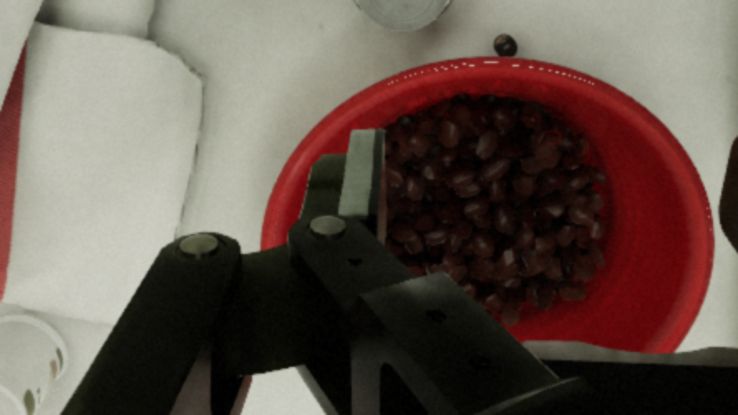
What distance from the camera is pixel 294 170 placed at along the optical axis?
0.930ft

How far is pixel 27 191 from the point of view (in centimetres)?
33.2

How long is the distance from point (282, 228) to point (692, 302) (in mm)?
151

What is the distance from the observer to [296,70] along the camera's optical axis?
32.5cm

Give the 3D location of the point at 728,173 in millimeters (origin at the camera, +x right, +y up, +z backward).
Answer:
(70, 7, -161)

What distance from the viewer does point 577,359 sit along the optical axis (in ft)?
0.328

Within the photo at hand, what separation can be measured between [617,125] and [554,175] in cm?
4.6

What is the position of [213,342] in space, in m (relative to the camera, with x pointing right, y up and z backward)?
(-0.020, -0.017, -0.107)

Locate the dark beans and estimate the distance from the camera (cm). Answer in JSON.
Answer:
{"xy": [496, 198], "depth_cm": 32.9}

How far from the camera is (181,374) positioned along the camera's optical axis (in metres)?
0.096

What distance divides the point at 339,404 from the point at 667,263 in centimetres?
22.1

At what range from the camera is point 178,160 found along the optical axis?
1.103ft

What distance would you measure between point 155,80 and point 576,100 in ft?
0.532

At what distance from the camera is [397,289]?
0.101 metres

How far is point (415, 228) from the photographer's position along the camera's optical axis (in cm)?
33.4

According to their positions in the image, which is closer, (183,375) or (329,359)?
(183,375)
